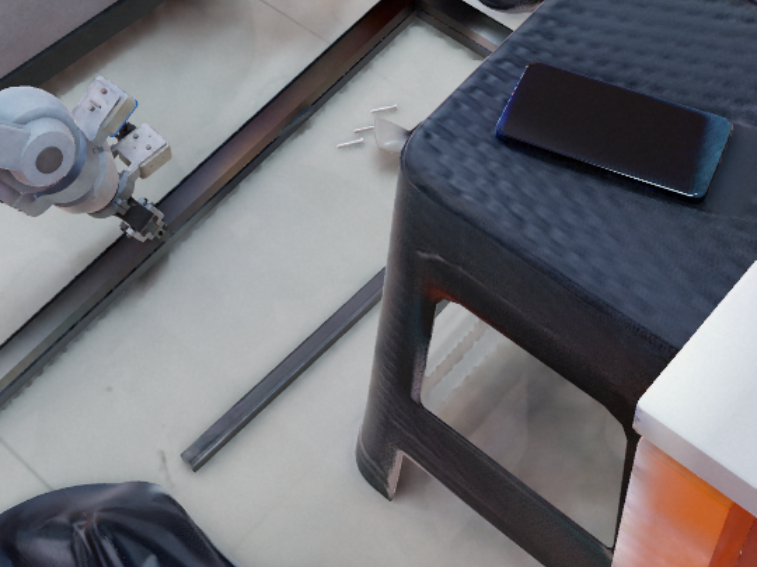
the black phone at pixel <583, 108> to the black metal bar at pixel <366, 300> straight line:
0.5m.
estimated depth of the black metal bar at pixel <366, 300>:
1.5m.
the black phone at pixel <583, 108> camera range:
1.0m.
